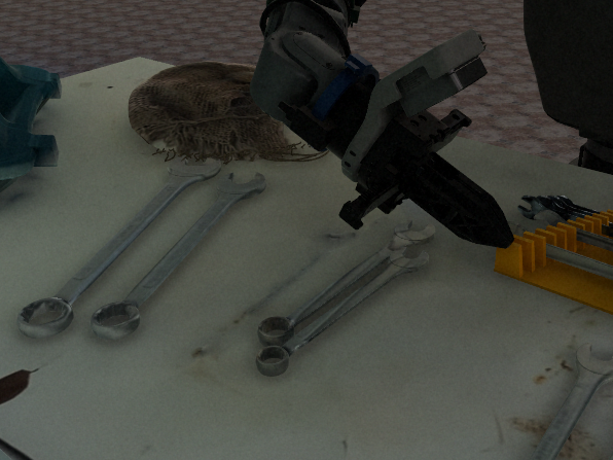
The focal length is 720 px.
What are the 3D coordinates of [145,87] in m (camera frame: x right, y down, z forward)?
(-0.162, -0.143, 0.739)

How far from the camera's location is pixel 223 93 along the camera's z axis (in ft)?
2.370

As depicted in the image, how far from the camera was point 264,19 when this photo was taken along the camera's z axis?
0.544 metres

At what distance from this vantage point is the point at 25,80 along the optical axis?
74.1 centimetres

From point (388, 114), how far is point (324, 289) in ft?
0.380

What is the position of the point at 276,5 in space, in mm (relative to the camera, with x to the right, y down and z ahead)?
(-22, -160, 526)

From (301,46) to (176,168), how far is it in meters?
0.200

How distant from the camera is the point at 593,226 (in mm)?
491

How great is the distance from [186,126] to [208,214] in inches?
5.84

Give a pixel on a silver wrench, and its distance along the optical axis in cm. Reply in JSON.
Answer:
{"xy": [591, 239], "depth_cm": 47.4}

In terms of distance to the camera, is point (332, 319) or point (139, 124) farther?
point (139, 124)

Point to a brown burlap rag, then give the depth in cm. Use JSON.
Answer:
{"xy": [197, 95], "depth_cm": 71.9}

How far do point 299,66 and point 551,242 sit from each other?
0.656ft

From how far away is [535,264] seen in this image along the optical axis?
0.474m

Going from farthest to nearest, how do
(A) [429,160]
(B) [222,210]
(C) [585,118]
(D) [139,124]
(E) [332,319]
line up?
(D) [139,124]
(C) [585,118]
(B) [222,210]
(A) [429,160]
(E) [332,319]

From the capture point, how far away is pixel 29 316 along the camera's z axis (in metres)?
0.458

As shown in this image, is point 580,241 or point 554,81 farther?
point 554,81

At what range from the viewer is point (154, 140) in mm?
672

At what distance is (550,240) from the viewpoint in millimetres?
470
